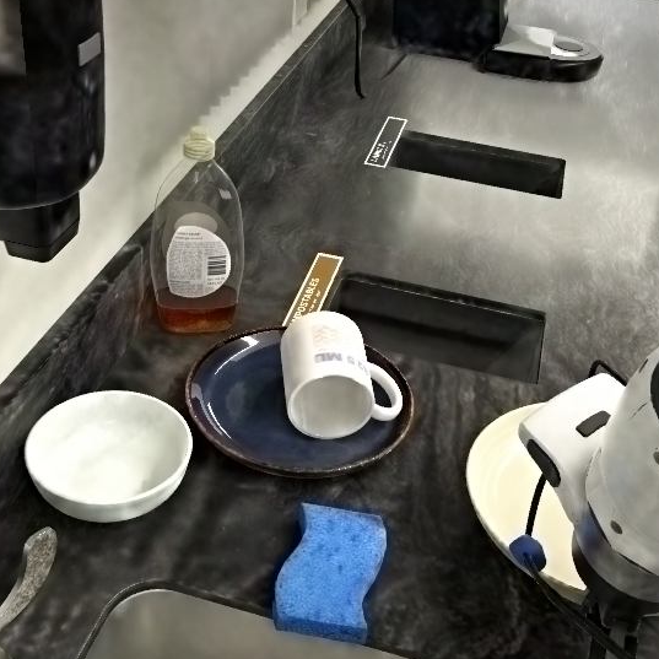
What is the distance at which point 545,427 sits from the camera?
530 mm

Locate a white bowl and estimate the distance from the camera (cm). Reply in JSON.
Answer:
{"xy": [90, 471], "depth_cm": 80.1}

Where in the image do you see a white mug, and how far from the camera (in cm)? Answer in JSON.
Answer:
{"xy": [316, 399], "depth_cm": 90.0}

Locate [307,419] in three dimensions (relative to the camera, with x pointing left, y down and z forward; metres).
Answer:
(0.021, 0.084, 0.869)

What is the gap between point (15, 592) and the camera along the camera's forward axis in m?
0.612

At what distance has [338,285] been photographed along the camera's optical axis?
1.118 meters

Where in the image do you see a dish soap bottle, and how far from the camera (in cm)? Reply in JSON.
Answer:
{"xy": [201, 248], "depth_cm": 92.2}

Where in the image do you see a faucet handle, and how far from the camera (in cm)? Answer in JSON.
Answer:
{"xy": [34, 570], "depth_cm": 61.8}

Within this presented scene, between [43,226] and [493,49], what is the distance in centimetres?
131.4

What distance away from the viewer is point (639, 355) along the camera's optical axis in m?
1.037

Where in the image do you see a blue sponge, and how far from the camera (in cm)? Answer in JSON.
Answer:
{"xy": [303, 603], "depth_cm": 69.2}

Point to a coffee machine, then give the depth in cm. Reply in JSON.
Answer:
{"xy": [466, 17], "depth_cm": 171.5}

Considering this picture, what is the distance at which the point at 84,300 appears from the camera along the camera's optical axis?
2.797ft

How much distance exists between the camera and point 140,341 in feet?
3.183

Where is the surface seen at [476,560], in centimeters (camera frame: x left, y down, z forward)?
(-12.3, 19.3, 77.3)

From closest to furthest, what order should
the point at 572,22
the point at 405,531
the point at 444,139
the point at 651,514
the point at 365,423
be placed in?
the point at 651,514
the point at 405,531
the point at 365,423
the point at 444,139
the point at 572,22

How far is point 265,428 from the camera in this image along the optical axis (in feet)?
2.843

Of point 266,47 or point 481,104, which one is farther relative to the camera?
point 481,104

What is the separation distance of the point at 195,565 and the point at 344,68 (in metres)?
1.163

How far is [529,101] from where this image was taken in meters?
1.634

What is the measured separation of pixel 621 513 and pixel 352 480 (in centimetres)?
40.7

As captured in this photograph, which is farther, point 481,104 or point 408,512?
point 481,104

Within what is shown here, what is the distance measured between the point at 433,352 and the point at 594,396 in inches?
24.57
